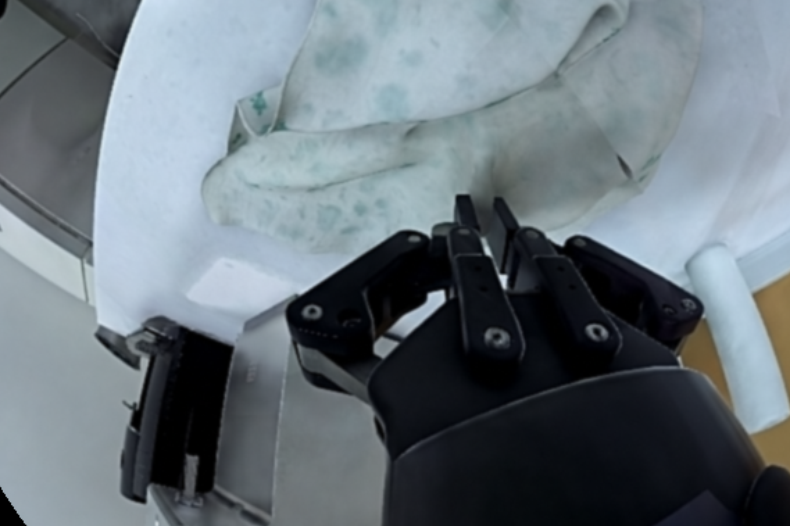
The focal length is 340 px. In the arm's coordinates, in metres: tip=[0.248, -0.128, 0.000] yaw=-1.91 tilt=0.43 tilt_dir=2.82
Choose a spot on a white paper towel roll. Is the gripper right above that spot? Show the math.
White paper towel roll: pixel (724, 293)
Spot straight below the gripper: (466, 141)
Offset right in the picture ≈ 0.303 m
Offset up in the picture ≈ -0.114 m
Picture right, in the arm's axes = (cos(yaw), sin(yaw)) = (cos(-1.91), sin(-1.91)) = (-0.333, -0.943)
Picture up, in the arm's axes = (-sin(yaw), cos(yaw)) = (0.943, -0.333)
Move = offset right × picture right + offset up × picture up = 0.303 × (-0.333, -0.943) + (-0.114) × (0.943, -0.333) = (-0.208, -0.248) m
New position = tip + move = (0.248, -0.128) + (-0.208, -0.248) = (0.040, -0.376) m
Length of the move = √((-0.208)² + (-0.248)²) = 0.324 m
Lined up (within 0.02 m)? 0.324 ≥ 0.02, so no
